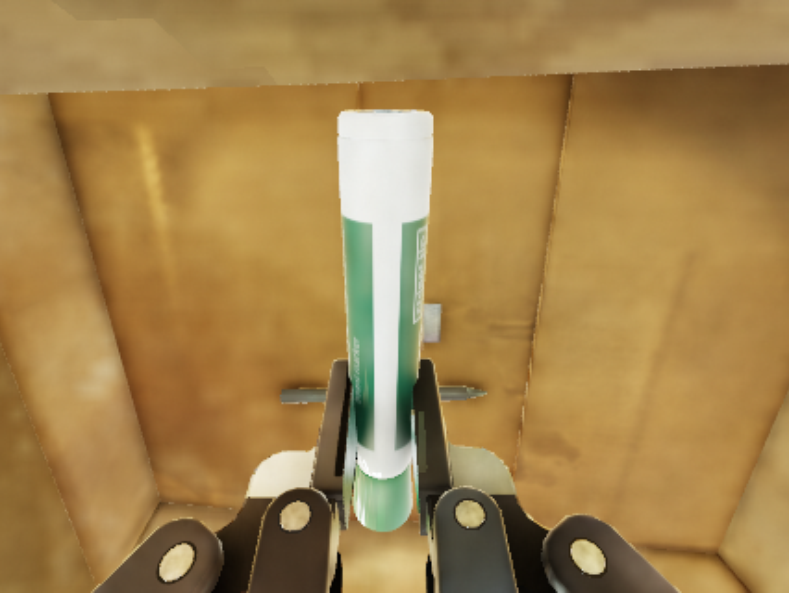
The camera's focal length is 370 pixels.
Distance from the fingertips to the slender pointed rod near (295, 395): 16.6 cm.
